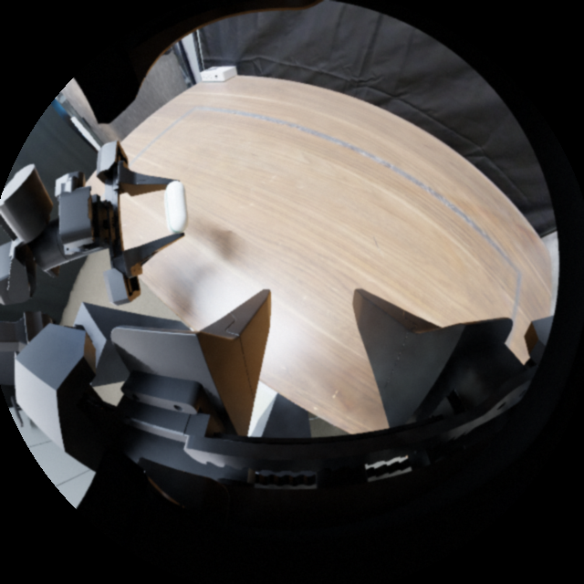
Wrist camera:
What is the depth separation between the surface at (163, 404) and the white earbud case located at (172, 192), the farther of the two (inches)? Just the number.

5.5

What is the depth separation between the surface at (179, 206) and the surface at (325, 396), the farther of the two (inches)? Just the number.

3.6

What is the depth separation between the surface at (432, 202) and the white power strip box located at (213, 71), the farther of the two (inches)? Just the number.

3.9

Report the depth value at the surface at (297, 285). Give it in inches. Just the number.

12.2

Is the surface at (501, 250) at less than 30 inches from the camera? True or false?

True.

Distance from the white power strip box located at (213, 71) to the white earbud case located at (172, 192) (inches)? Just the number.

30.8

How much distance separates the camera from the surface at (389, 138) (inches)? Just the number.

14.9

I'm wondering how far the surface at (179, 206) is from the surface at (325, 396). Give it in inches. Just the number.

12.0

